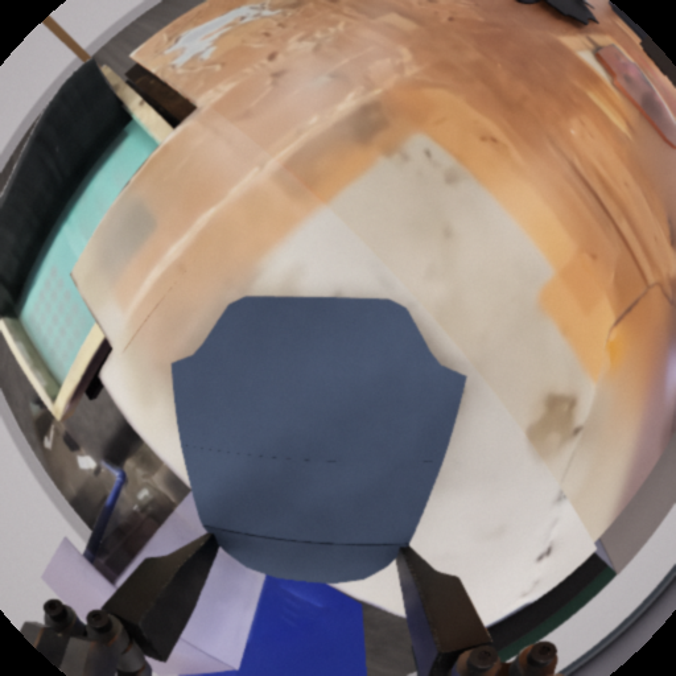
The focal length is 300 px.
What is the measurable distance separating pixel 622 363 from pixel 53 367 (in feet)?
2.37

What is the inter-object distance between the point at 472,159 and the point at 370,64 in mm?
75

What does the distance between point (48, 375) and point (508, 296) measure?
0.65 meters

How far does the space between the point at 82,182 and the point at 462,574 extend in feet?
2.14

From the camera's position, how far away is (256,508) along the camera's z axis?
9.0cm

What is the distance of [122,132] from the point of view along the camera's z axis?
302 millimetres

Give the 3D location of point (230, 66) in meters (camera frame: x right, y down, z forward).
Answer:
(-0.060, -0.150, 0.109)

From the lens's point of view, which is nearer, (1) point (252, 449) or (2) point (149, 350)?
(1) point (252, 449)

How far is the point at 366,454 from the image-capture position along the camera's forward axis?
94 millimetres

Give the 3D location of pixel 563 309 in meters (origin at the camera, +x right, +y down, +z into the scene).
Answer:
(0.109, -0.014, 0.116)

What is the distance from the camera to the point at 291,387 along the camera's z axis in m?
0.10

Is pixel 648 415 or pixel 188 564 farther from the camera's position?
pixel 648 415

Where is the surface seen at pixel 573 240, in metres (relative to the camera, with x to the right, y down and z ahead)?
(0.120, -0.050, 0.114)

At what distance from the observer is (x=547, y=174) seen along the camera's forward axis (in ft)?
0.37

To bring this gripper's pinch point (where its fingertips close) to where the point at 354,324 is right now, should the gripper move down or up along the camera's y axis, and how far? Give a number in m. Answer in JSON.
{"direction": "up", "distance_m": 0.083}

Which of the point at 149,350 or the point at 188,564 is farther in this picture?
the point at 149,350

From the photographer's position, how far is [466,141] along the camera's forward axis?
11.2 centimetres

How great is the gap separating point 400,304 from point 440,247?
0.098ft

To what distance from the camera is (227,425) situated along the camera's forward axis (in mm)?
99

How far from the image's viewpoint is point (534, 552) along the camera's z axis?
4.90 inches

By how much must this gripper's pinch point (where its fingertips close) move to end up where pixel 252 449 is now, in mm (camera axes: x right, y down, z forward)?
(-17, -40, -1)

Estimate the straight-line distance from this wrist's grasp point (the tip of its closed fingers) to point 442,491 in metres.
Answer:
0.07

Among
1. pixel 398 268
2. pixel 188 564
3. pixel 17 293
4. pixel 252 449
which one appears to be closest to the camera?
pixel 188 564

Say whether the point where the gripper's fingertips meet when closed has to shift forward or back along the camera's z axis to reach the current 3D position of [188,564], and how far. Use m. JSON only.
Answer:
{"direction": "back", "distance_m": 0.031}

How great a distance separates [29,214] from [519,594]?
2.394ft

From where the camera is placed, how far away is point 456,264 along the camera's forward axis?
0.12m

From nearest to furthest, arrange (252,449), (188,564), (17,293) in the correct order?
(188,564) → (252,449) → (17,293)
